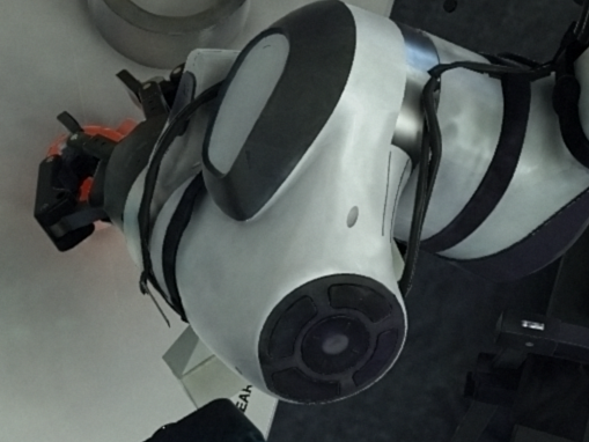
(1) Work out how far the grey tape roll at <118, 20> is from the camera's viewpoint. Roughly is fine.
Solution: Approximately 1.6 metres.
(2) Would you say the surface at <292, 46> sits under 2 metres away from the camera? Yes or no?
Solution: Yes
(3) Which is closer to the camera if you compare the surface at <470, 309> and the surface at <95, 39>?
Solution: The surface at <95, 39> is closest.
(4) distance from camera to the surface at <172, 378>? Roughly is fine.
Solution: About 1.6 metres from the camera.
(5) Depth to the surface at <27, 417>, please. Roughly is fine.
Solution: Around 1.6 metres.
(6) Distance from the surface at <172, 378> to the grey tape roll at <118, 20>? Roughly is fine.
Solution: ~0.2 metres
